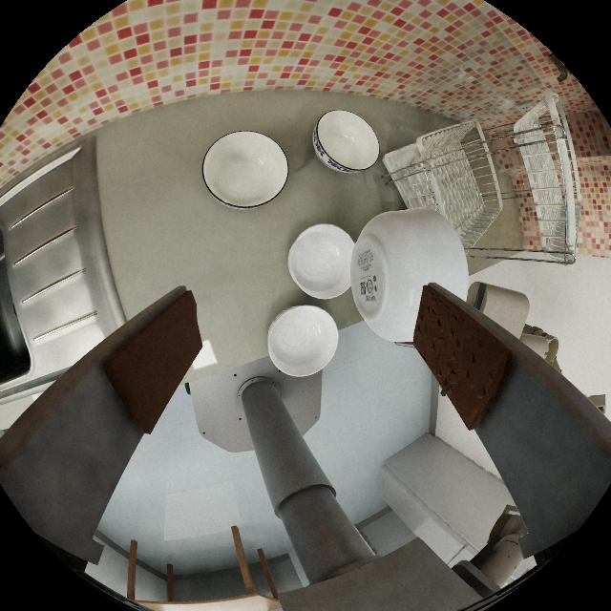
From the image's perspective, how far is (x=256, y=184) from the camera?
17.08 inches

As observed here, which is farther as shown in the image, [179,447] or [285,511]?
[179,447]

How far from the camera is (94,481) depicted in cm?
2.7

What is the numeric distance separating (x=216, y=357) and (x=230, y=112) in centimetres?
52.3

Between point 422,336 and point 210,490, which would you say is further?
point 210,490

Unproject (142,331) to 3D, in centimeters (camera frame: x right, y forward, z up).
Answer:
(-4.2, 5.3, -0.7)

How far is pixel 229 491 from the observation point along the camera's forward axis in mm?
1392

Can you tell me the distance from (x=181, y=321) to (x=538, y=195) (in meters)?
0.544

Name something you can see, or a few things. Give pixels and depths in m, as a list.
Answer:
- white dish rack [545,191]: 0.294 m
- white bowl [244,179]: 0.424 m

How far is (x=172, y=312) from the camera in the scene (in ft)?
0.225

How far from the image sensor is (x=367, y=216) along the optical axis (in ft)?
1.755

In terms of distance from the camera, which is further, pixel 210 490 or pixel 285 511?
pixel 210 490

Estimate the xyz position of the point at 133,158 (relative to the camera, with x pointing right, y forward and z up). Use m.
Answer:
(-0.344, 0.338, 0.292)

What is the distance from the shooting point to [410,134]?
21.58 inches

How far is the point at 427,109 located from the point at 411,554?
1.148 metres

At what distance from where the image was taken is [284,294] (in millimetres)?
495

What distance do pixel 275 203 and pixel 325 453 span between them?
1784mm

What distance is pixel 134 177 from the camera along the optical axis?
34.7cm
